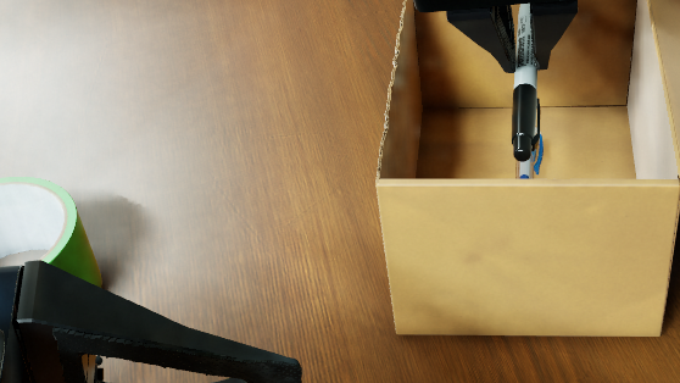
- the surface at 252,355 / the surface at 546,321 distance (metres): 0.254
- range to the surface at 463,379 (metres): 0.511
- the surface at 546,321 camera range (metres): 0.516
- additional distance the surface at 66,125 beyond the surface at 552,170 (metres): 0.093
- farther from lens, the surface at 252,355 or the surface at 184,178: surface at 184,178
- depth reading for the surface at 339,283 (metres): 0.569
